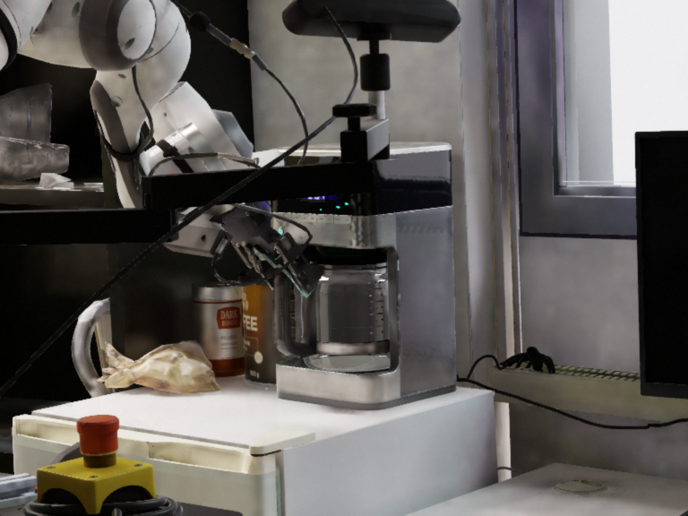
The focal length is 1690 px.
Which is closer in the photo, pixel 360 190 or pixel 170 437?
pixel 360 190

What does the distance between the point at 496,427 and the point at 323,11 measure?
1.25 meters

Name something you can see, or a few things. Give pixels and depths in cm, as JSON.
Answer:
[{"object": "crumpled brown bag", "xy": [189, 364], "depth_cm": 252.3}]

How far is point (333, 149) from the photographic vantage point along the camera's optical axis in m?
2.35

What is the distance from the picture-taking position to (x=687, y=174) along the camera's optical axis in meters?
2.08

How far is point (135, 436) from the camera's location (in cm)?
223.7

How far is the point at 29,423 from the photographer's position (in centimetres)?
237.8

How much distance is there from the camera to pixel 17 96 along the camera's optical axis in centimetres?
286.2

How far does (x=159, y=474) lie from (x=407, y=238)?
48.5cm

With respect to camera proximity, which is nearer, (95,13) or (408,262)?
(95,13)

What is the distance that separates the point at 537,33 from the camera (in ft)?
8.34

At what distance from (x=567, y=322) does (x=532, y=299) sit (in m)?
0.07

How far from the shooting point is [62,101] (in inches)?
120.85

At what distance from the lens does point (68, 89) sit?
3.06 m

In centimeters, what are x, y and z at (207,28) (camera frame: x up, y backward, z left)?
(26.1, -192.3, 15.5)

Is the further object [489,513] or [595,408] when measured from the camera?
[595,408]

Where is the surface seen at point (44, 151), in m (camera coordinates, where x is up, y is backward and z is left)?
(0.172, -2.730, 0.484)

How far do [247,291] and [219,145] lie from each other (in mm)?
467
